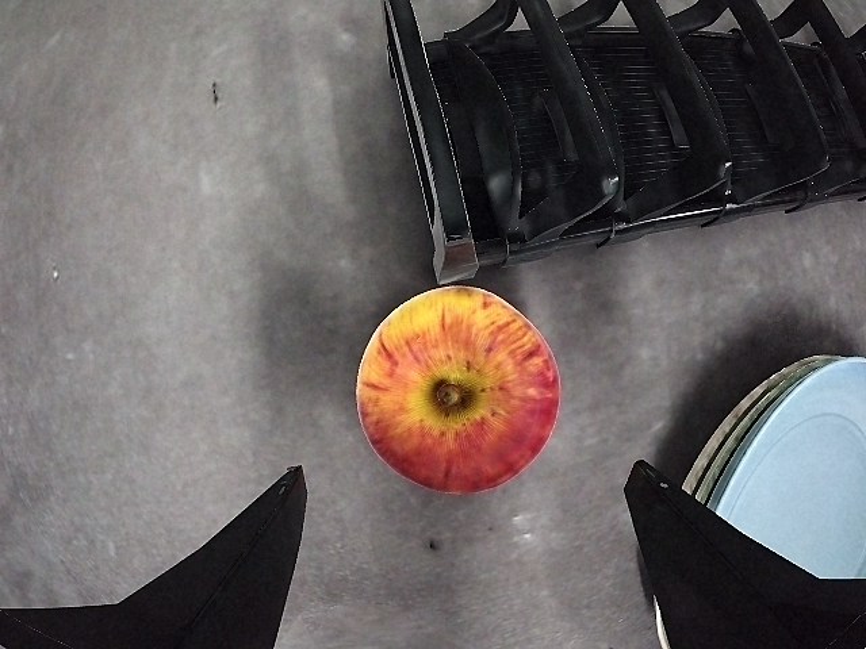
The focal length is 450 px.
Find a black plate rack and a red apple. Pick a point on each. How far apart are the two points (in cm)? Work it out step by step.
Black plate rack: pixel (581, 134), depth ≈ 12.7 cm
Red apple: pixel (443, 394), depth ≈ 12.9 cm
Offset in the image plane ≈ 9.1 cm
Depth offset = 12.9 - 12.7 = 0.2 cm
Straight-line distance = √(offset in the image plane² + depth offset²) = √(9.1² + 0.2²) = 9.1 cm
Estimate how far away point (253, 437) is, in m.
0.191
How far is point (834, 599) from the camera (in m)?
0.042
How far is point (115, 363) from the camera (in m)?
0.192
